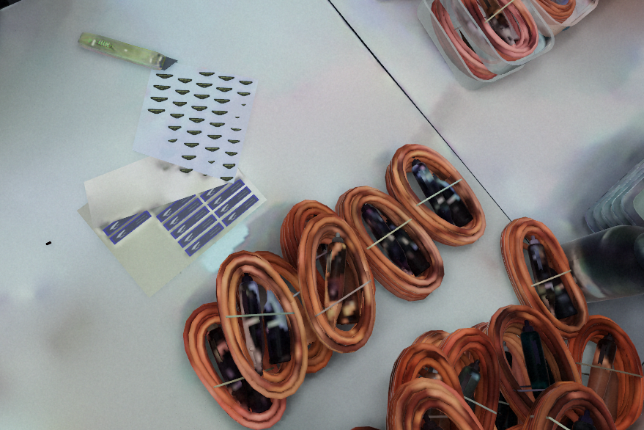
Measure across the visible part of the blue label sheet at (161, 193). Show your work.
Actual span ≈ 13.5 cm
Edges: (135, 161), (208, 248)
Span in the image = √((208 − 135)² + (248 − 161)²) = 114 px
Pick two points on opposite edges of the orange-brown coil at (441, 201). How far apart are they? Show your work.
Actual span ≈ 14.3 cm
Edges: (395, 153), (477, 239)
Span in the image = √((477 − 395)² + (239 − 153)²) = 119 px
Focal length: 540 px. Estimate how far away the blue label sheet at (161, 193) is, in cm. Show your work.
Depth = focal length × actual span / span in the image = 540 × 13.5 / 114 = 63.9 cm
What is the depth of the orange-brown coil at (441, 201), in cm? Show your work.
Depth = focal length × actual span / span in the image = 540 × 14.3 / 119 = 64.9 cm
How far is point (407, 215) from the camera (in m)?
0.646
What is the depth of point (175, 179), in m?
0.646
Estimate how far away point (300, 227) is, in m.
0.614
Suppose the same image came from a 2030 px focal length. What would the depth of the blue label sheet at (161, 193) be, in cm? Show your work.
Depth = focal length × actual span / span in the image = 2030 × 13.5 / 114 = 240.4 cm
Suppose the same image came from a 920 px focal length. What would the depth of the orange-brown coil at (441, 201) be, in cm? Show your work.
Depth = focal length × actual span / span in the image = 920 × 14.3 / 119 = 110.6 cm
